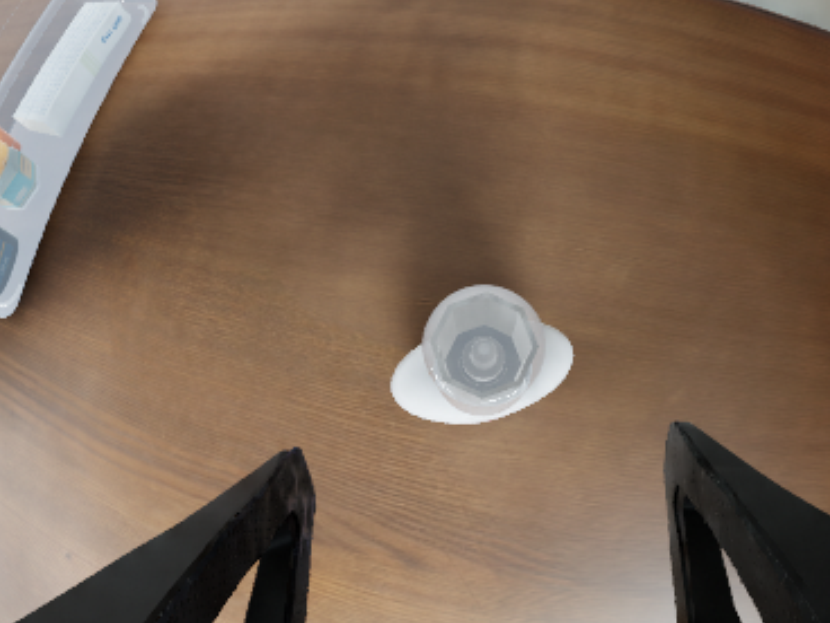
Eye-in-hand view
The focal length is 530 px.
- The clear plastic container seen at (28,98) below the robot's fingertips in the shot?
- Nope.
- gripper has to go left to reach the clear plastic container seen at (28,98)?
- yep
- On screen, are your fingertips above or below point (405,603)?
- The fingertips appear above point (405,603) in the 2D image.
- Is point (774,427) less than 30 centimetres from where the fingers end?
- yep
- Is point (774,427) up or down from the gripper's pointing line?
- It's down in the gripper's frame.
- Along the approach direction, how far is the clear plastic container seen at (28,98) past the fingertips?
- The clear plastic container seen at (28,98): 0.207 metres.
